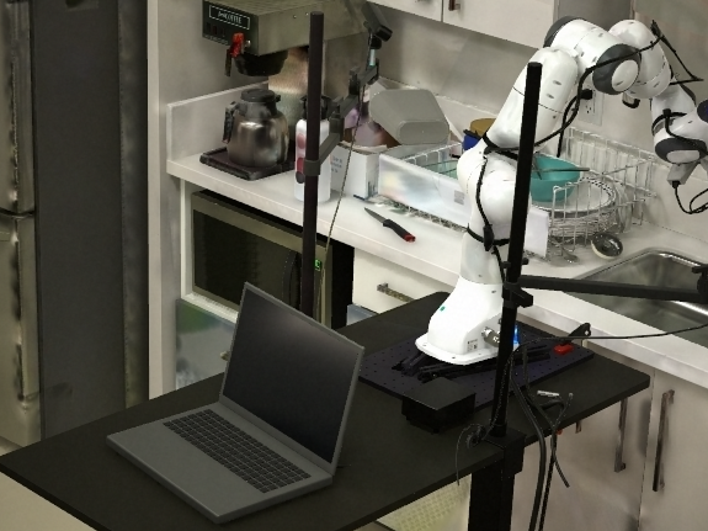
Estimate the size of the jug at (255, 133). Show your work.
Physical span: about 21.0 cm
Opposite edges: (255, 88), (255, 167)
Span in pixels = 167 - 88 = 79 px
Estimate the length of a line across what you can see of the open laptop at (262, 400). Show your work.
Physical span: about 40.4 cm
Opposite edges: (188, 503), (319, 322)
Span in pixels = sqrt((319 - 188)^2 + (503 - 322)^2) = 223 px
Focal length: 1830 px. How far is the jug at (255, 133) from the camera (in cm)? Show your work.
Depth = focal length * physical span / span in pixels = 1830 * 21.0 / 79 = 486.5 cm
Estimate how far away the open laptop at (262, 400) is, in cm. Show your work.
Depth = focal length * physical span / span in pixels = 1830 * 40.4 / 223 = 331.5 cm
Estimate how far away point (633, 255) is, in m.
4.434
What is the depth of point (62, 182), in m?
4.840
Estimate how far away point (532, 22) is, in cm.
430.8
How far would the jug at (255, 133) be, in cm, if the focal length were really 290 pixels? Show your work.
Depth = focal length * physical span / span in pixels = 290 * 21.0 / 79 = 77.1 cm
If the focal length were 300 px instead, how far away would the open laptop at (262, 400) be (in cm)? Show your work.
Depth = focal length * physical span / span in pixels = 300 * 40.4 / 223 = 54.3 cm
